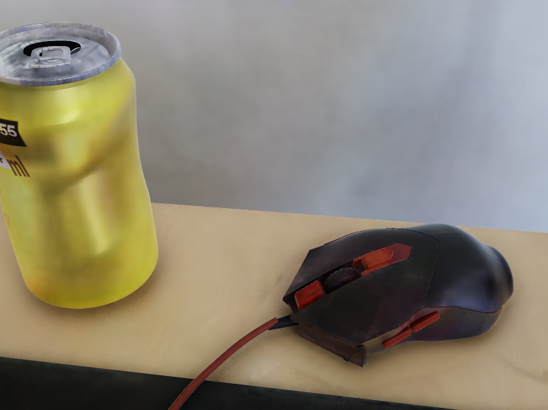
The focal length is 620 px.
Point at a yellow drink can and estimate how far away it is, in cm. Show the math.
Pixel: (96, 216)
Edges: (42, 21), (82, 308)
Size in pixels = √((82 - 42)² + (308 - 21)²) = 290 px
Real size ≈ 12.9 cm
Distance from the camera = focal length · real size / size in pixels = 620 · 12.9 / 290 = 27.6 cm
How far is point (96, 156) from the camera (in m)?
0.27
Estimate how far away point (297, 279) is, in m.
0.31
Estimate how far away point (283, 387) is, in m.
0.28
